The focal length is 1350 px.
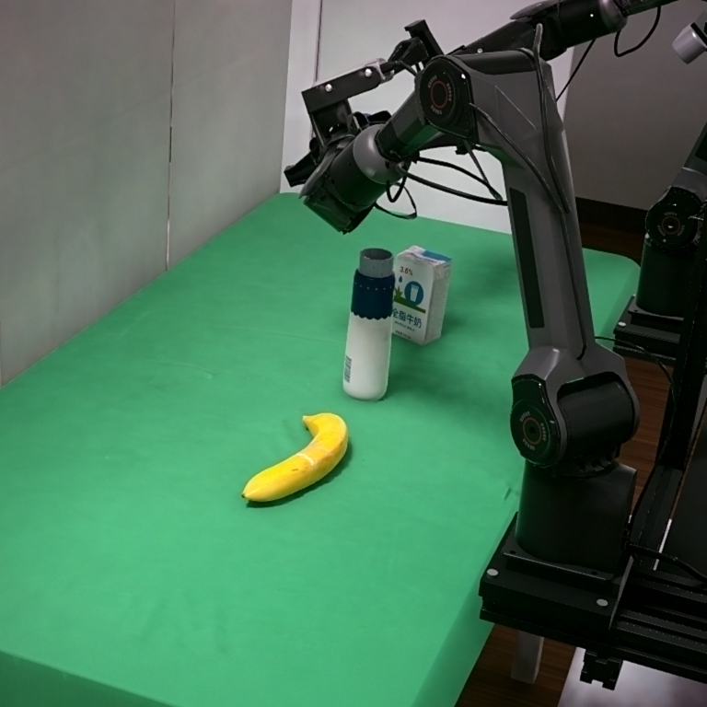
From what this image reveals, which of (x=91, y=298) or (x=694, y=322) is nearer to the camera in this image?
(x=694, y=322)

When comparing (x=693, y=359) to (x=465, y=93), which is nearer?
(x=465, y=93)

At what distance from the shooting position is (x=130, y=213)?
168.4cm

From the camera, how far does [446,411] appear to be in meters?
1.511

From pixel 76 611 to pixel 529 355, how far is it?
0.432 metres

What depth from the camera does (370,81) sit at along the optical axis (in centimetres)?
140.1

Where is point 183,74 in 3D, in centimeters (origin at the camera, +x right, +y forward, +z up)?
(-21.9, 174.0, 36.0)

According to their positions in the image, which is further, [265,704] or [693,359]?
[693,359]

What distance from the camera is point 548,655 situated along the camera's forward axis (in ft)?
7.690

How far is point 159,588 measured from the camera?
116.6 cm

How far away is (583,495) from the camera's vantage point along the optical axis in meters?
1.106

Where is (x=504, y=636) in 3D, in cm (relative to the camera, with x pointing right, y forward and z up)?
(26.5, 238.4, -49.9)

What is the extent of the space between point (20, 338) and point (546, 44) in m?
0.706

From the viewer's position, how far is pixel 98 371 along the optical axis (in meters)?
1.532

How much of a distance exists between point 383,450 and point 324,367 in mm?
199

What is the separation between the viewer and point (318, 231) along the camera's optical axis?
2.003 meters

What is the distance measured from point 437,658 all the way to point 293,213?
1075mm

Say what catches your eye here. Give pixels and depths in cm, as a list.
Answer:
- yellow banana (284, 482): 130.0 cm
